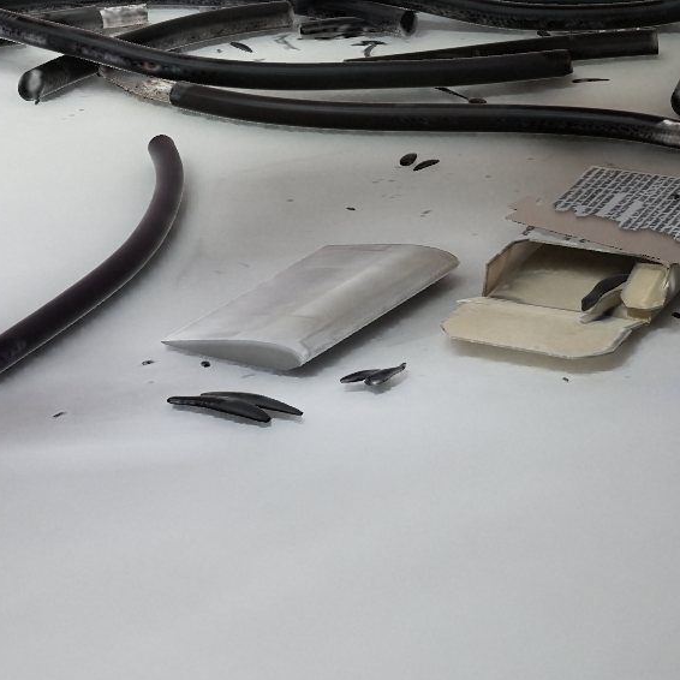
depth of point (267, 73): 24 inches
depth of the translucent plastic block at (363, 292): 20 inches
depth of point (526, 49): 25 inches
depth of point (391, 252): 21 inches
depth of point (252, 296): 21 inches
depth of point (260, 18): 26 inches
